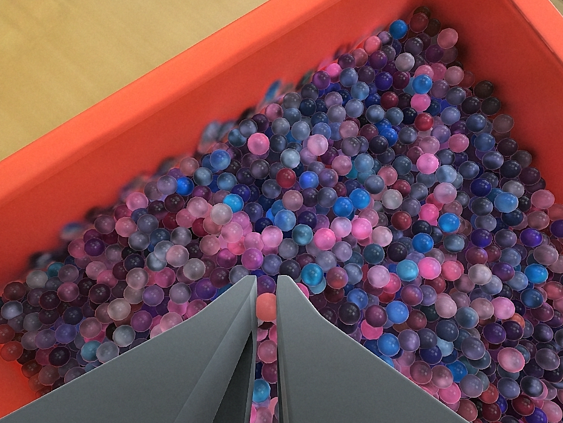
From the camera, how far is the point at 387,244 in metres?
0.135

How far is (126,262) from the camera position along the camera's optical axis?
5.39 inches

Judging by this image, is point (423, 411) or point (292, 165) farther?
point (292, 165)

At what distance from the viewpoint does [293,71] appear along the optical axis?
0.143 meters

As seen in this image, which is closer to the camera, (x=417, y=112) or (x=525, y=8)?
(x=525, y=8)

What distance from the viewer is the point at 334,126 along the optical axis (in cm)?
14.5

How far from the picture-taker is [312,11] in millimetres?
122

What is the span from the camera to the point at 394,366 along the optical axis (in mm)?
131

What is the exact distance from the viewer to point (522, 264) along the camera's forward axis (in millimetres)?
154

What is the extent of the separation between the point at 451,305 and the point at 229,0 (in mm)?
164

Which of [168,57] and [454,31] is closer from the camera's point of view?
[454,31]

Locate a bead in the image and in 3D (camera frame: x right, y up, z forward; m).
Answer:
[348,311], at (0.021, -0.032, 0.122)

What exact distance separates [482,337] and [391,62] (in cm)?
11.0

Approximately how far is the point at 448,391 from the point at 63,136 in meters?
0.149

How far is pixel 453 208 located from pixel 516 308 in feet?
0.151

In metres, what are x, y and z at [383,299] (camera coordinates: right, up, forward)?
(0.036, -0.031, 0.136)

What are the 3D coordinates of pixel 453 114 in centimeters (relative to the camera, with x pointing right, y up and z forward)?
(6.7, 3.8, 14.8)

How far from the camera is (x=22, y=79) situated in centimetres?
17.7
